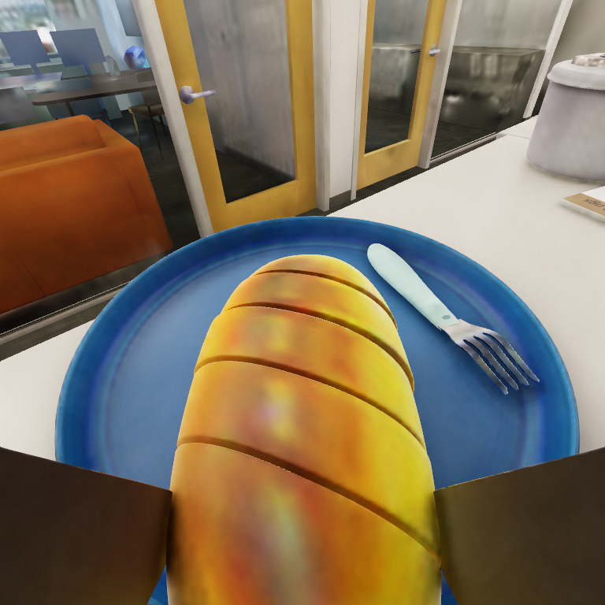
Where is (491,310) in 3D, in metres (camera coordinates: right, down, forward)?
(0.115, 0.005, 0.203)

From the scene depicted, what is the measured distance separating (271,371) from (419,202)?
0.293 metres

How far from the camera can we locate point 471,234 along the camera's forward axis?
282mm

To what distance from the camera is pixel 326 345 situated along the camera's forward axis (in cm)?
9.8

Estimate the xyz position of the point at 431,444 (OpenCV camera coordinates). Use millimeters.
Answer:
(57, 63, 148)

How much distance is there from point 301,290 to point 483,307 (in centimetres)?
14.3

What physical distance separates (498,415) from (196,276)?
0.678 ft

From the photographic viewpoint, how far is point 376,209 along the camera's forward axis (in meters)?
0.323

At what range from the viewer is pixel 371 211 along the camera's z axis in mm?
321

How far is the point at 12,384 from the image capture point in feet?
0.619

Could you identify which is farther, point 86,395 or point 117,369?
point 117,369

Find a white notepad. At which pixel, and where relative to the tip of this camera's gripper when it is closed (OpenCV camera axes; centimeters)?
[588, 205], offset (25.5, -14.1, 20.8)

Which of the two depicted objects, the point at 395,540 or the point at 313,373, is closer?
the point at 395,540

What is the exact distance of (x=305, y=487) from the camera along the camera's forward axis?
7.1cm

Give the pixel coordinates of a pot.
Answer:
(582, 66)

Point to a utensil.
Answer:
(447,321)

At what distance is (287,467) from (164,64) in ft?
6.207

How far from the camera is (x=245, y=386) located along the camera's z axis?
0.295 ft

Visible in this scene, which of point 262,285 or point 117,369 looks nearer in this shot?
point 262,285

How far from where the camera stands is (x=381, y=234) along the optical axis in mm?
257
